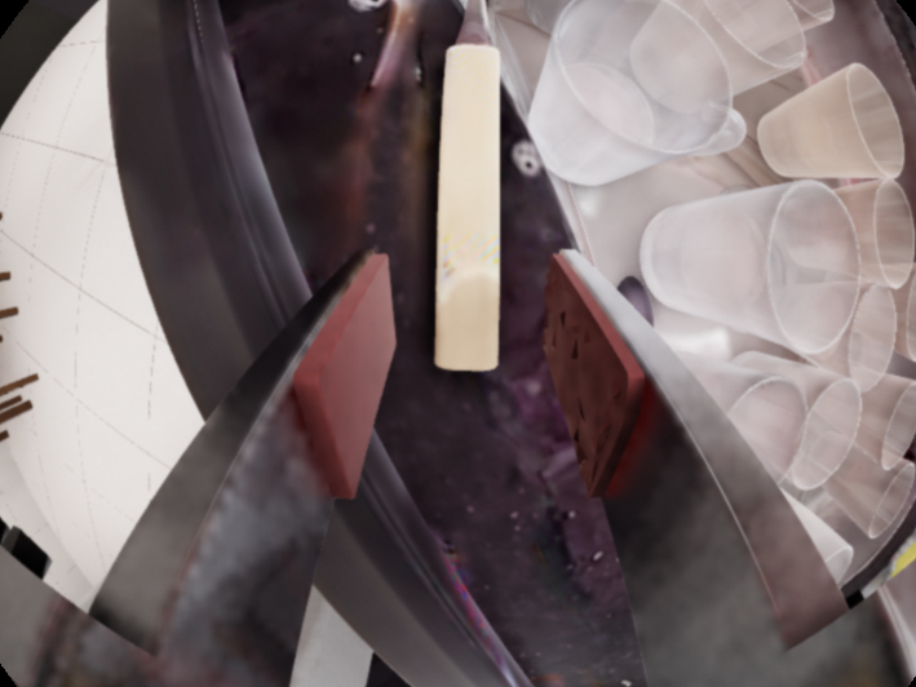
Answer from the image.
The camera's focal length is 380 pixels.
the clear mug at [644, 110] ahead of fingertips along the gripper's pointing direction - 0.135 meters
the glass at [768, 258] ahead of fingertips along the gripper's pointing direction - 0.032 meters
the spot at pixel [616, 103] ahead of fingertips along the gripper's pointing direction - 0.134 meters
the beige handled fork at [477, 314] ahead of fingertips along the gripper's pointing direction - 0.015 meters
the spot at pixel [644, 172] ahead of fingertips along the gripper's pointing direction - 0.159 meters
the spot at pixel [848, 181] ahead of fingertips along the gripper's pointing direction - 0.167 meters
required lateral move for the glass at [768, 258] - right
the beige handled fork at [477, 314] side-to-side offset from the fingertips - 0.003 meters right
